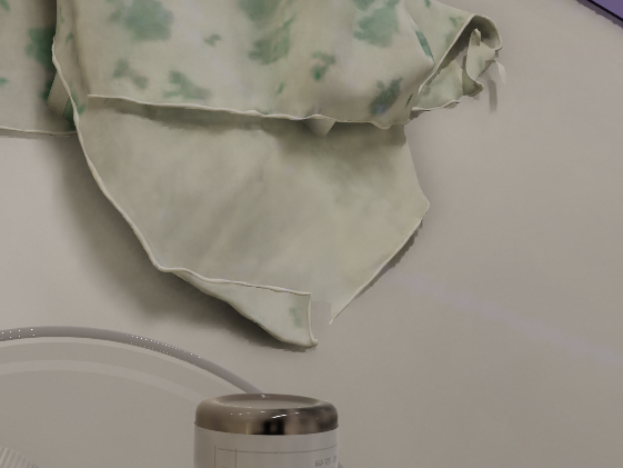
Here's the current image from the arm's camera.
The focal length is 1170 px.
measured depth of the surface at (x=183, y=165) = 12 inches
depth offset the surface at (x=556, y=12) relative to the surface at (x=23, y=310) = 5 inches
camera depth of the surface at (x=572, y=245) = 14 inches
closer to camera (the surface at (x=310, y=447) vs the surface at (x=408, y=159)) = the surface at (x=310, y=447)
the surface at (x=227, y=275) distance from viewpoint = 12 inches
